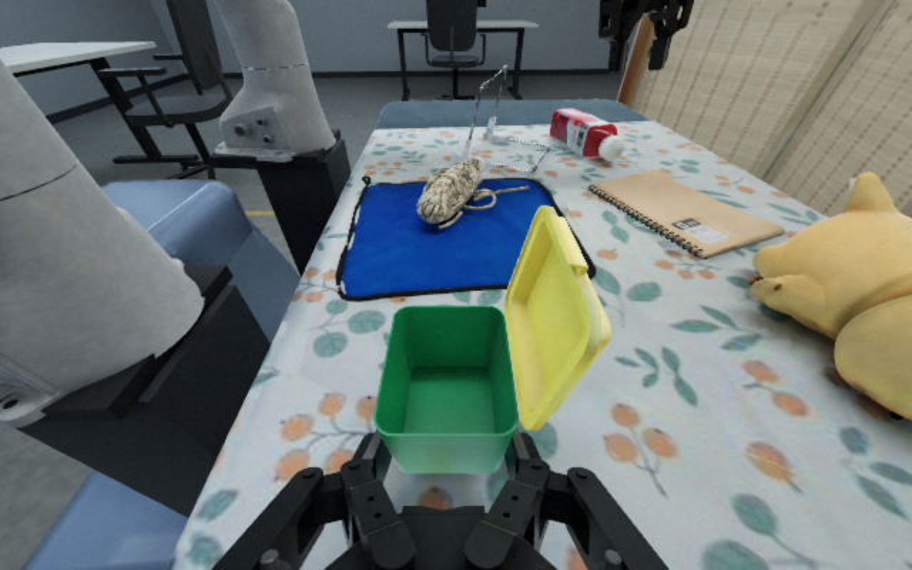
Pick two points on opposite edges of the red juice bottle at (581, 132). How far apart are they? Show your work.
Real size ≈ 7.6 cm
Edge pixels: (573, 151), (589, 114)
Size in the image = √((589 - 573)² + (151 - 114)²) = 40 px
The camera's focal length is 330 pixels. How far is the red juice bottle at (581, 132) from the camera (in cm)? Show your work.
Depth = focal length × real size / size in the image = 330 × 7.6 / 40 = 62.7 cm
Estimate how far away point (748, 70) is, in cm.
86.2
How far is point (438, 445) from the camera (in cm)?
15.7
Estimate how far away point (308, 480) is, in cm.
13.6
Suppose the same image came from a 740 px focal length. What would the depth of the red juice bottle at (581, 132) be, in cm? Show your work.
Depth = focal length × real size / size in the image = 740 × 7.6 / 40 = 140.6 cm
